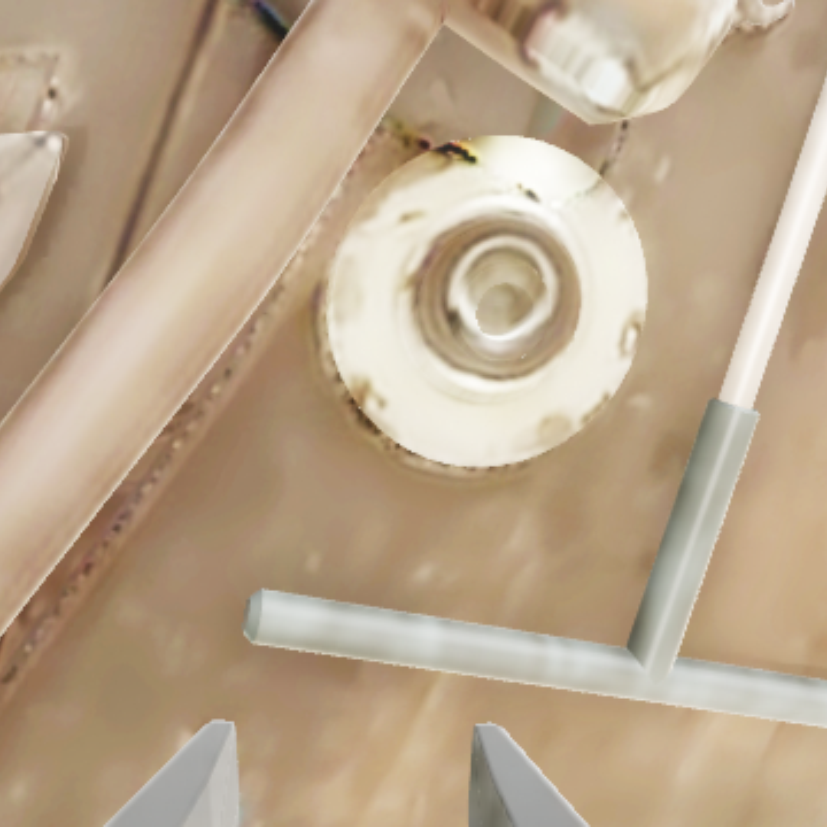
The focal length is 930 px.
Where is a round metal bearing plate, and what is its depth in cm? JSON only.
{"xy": [485, 276], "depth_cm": 16.9}
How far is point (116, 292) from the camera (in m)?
0.151
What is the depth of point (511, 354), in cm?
17.3
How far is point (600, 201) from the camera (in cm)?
17.6
